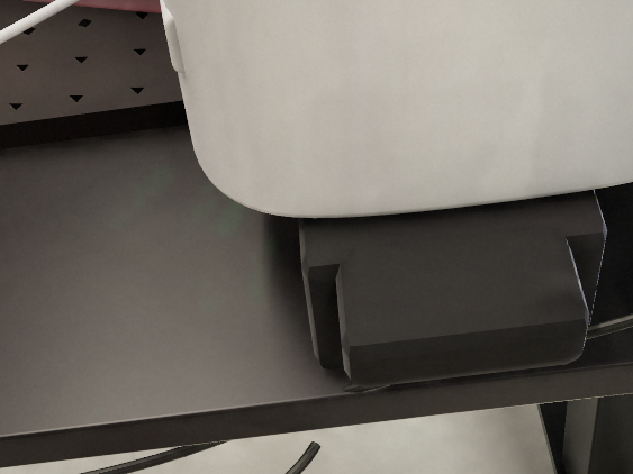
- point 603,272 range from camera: 362mm
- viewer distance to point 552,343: 287mm
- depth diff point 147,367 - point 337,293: 55mm
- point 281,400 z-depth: 342mm
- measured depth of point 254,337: 361mm
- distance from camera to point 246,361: 354mm
